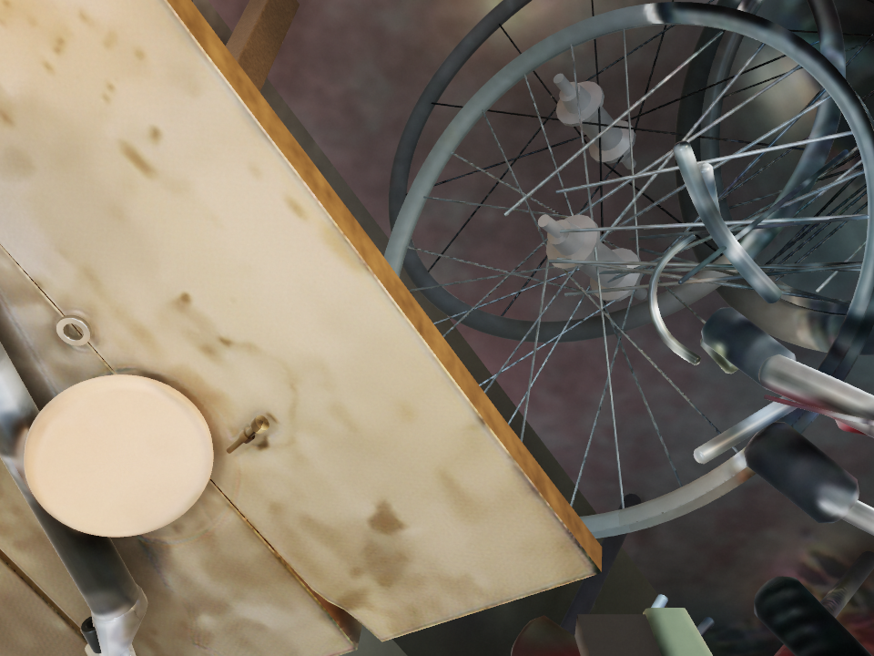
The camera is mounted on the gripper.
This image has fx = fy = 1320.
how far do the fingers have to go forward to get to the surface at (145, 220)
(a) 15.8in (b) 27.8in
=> a
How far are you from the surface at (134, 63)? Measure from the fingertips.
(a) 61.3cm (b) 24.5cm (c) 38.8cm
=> c
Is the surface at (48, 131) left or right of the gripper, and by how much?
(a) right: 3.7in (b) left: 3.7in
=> b
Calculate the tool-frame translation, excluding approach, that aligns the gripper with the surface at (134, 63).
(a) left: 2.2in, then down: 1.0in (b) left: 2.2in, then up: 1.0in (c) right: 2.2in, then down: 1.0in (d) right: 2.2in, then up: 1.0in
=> a
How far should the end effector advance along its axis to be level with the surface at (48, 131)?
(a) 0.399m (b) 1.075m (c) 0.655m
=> a
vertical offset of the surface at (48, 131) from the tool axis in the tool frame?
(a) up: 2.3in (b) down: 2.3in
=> b
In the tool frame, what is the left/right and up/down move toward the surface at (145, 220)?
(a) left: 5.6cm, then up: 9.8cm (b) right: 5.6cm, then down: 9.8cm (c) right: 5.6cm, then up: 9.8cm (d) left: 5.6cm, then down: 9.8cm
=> d
